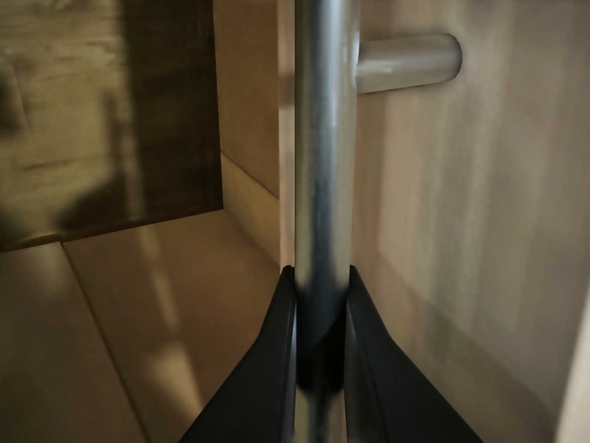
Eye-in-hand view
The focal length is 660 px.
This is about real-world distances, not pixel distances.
- Euclidean the spot at pixel x=46, y=432–the spot at pixel x=227, y=438: 48 cm.
- the spot at pixel x=535, y=226 camera distance: 12 cm.
- the spot at pixel x=585, y=14 camera range: 10 cm.
- the spot at pixel x=55, y=423 depth: 53 cm.
